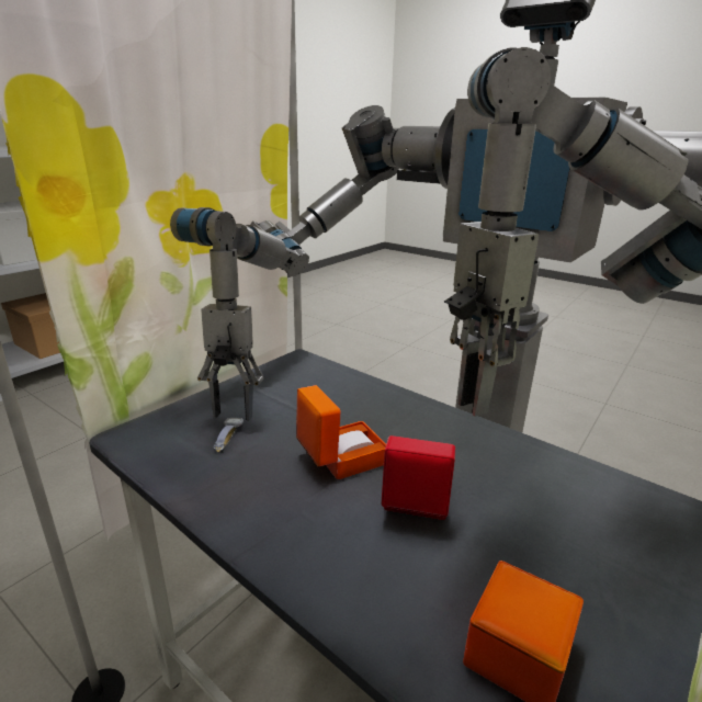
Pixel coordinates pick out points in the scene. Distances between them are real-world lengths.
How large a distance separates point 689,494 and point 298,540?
1899mm

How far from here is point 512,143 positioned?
19.15 inches

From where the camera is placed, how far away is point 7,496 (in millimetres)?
1872

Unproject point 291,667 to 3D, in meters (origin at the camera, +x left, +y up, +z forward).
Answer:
(0.157, -0.832, 1.302)

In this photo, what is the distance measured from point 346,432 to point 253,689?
80.4 centimetres

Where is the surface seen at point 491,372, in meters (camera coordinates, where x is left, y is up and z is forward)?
(-0.170, -0.026, 0.598)

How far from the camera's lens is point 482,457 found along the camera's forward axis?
36.38 inches

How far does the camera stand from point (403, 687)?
1.778 ft

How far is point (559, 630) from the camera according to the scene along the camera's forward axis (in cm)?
52.6

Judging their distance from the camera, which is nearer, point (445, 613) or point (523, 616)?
point (523, 616)

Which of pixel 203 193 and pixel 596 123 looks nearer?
pixel 596 123

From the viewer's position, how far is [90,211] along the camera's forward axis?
2.753 ft

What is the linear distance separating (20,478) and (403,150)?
1.921m

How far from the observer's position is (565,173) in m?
0.880

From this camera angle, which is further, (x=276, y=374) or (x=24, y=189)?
(x=276, y=374)

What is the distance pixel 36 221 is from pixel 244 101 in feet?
1.604

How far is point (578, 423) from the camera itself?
2418mm
